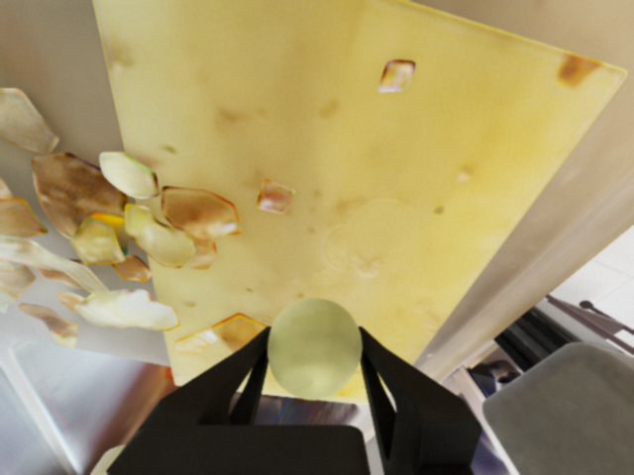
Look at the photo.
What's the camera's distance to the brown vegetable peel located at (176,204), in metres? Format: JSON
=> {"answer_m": 0.128}
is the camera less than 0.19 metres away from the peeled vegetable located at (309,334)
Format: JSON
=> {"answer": true}
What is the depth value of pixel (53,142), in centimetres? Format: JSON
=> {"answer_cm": 12.2}
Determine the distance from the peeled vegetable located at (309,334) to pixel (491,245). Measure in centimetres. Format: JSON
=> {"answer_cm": 16.1}
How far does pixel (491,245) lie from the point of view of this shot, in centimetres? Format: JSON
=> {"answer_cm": 15.1}
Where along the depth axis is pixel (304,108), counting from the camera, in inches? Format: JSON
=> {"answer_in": 4.3}
